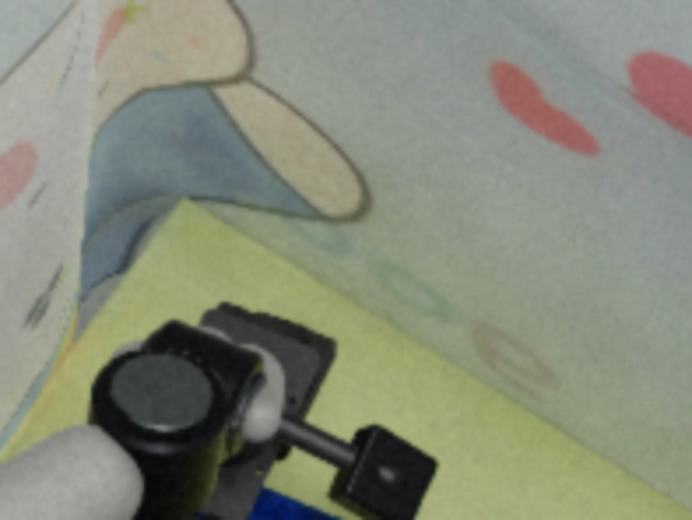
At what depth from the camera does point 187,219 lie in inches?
83.00

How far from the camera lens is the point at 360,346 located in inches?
82.11

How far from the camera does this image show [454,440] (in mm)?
2068

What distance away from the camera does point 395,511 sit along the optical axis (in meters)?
1.80

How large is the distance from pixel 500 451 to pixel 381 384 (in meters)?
0.08

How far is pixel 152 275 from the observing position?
2093 mm

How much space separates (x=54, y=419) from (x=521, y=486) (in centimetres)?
26.7

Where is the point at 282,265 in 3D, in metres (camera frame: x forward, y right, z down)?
(2.102, -0.037, 0.003)

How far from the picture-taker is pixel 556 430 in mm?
2075

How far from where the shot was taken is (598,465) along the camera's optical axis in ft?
6.79

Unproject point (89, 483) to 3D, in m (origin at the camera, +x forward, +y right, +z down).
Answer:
(1.621, -0.114, 0.099)

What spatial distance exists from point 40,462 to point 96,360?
1.480ft

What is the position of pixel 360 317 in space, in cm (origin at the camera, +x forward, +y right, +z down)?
(209.2, 0.8, 3.3)

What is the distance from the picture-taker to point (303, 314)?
2.09 metres

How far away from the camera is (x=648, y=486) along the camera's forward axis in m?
2.07

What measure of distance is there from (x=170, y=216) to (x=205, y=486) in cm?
45.6
